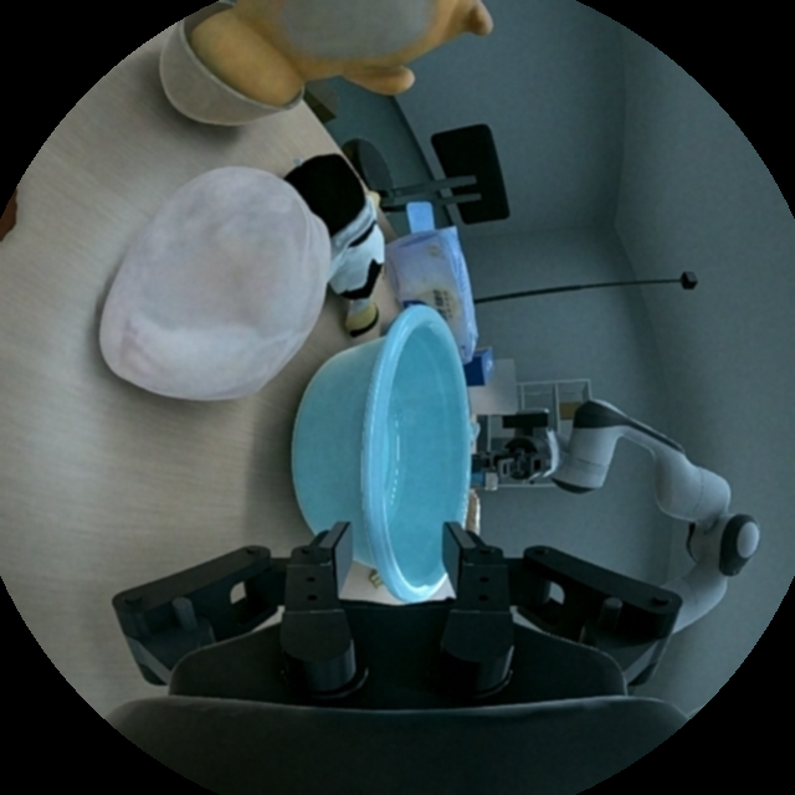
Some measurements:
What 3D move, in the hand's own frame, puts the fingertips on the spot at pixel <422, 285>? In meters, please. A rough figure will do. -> 0.03 meters right, then 0.24 meters up, then 0.21 meters forward.
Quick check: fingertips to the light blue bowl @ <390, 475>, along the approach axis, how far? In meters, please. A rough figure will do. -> About 0.22 meters.
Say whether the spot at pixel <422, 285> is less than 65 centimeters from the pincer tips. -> Yes.
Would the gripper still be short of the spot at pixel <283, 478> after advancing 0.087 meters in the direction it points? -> No.
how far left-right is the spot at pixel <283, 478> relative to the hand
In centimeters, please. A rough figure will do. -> 8 centimeters left.
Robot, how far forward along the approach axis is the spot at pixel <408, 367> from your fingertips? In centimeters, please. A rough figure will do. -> About 18 centimeters.
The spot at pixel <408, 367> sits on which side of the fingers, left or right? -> Right.
